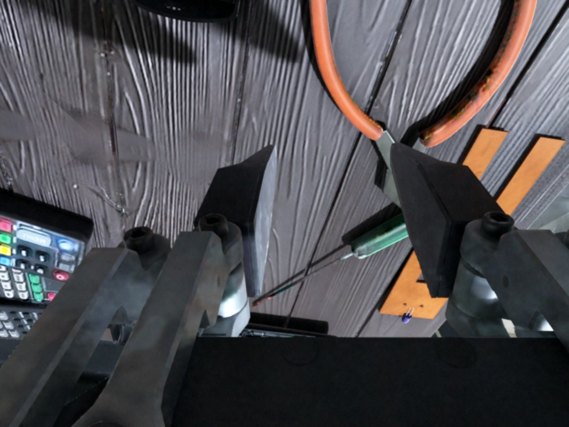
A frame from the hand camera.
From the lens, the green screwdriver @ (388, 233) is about 21.5 cm away.
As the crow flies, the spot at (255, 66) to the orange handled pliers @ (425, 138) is 8.0 cm.
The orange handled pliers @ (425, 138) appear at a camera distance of 17.7 cm.
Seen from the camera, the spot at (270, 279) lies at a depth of 26.4 cm.
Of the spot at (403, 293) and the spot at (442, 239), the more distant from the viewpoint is the spot at (403, 293).
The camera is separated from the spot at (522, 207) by 21.3 cm.
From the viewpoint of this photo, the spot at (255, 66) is 16.7 cm away.
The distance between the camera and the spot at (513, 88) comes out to 17.0 cm.
